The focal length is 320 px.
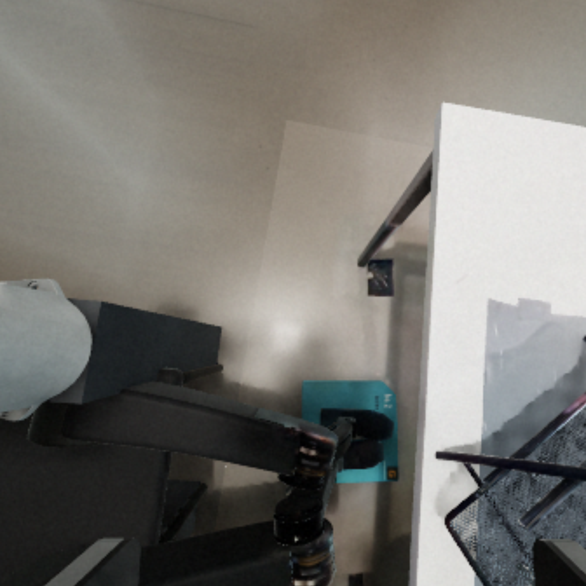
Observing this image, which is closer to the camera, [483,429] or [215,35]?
[483,429]

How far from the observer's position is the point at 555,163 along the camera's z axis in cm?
41.8

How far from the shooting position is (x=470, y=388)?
374 millimetres

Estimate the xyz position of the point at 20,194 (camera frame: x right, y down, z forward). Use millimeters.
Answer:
(-919, -336, 1259)

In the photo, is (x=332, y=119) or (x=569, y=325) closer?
(x=569, y=325)

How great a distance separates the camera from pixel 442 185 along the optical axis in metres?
0.420

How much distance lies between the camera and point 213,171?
4.088 feet

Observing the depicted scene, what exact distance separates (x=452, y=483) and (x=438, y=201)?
36.6 centimetres

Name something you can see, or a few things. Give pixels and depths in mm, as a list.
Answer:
- teal box [311, 407]: 1052 mm

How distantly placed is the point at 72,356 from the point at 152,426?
17.5cm

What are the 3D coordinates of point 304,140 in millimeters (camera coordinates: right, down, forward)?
(60, -592, 1253)

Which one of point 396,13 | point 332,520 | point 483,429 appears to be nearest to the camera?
point 483,429

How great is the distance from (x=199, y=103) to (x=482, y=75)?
1.181m

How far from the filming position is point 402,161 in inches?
48.16

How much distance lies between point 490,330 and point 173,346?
64.3 cm

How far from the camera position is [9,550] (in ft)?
2.131

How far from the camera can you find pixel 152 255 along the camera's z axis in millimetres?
1203

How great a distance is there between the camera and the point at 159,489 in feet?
2.165
